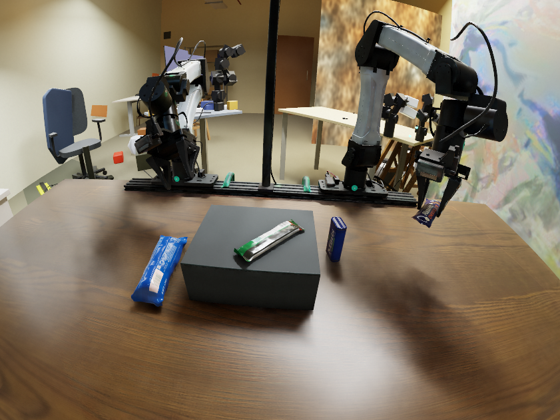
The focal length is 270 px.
Measure the straight-line distance from the blue long snack packet at pixel column 165, row 269 to the blue rectangular container at pixel column 337, row 247. About 311mm.
Compare the spot at column 206, row 408 with the black container box at pixel column 219, row 233: which one is closer to the camera? The spot at column 206, row 408.
In this picture, how far from the camera is the spot at column 145, row 397? About 249mm.
Distance of the dark blue chocolate bar at pixel column 429, row 211 from the lens? About 411mm.
How far is the blue long snack packet at pixel column 165, row 269 from me, looking through this camera? About 420mm.
Estimate the distance from the camera to the spot at column 173, row 280. About 441mm.
For this image, determine the depth of the blue rectangular container at pixel column 337, row 247. About 492mm.
